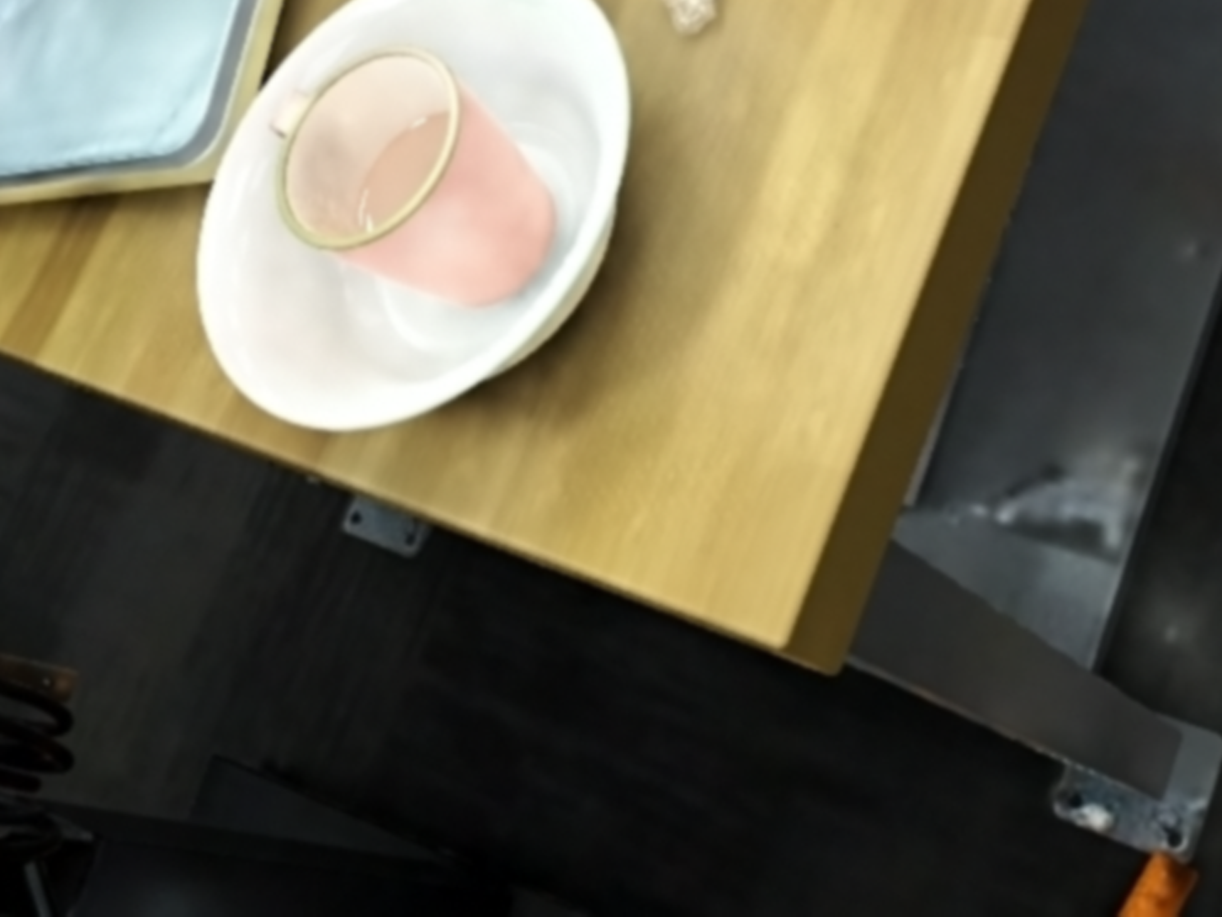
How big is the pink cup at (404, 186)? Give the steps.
Actual size ≈ 8.5 cm
Edge pixels: (315, 89), (506, 298)
Size in pixels = sqrt((506 - 315)^2 + (298 - 89)^2) = 283 px
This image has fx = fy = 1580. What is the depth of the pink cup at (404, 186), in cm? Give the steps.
Depth = focal length * actual size / size in pixels = 1580 * 8.5 / 283 = 47.5 cm
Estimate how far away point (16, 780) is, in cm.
64.2
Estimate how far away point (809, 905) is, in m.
1.125
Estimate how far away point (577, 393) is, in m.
0.478
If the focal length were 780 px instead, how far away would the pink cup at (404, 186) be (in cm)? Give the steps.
Depth = focal length * actual size / size in pixels = 780 * 8.5 / 283 = 23.4 cm
